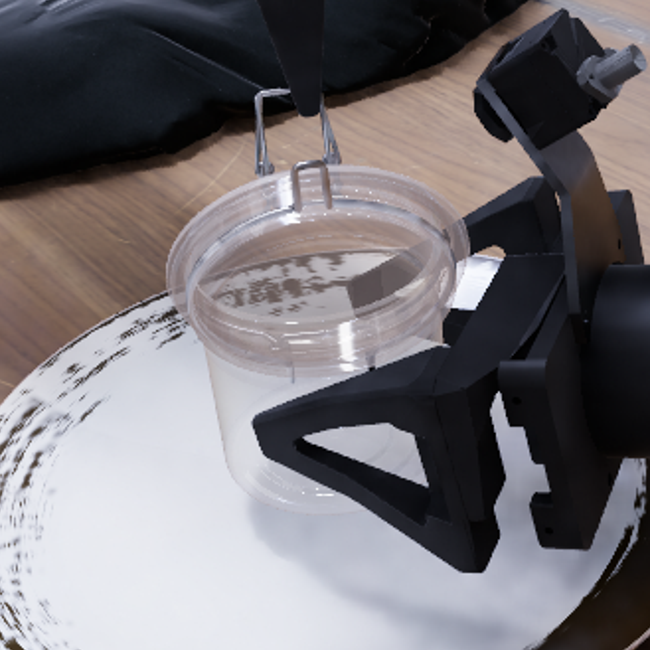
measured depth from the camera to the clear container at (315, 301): 366 millimeters.
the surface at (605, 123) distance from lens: 709 millimeters.
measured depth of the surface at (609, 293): 403 millimeters.
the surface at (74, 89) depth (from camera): 722 millimeters.
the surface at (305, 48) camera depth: 341 millimeters.
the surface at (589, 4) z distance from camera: 834 millimeters.
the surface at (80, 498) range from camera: 508 millimeters.
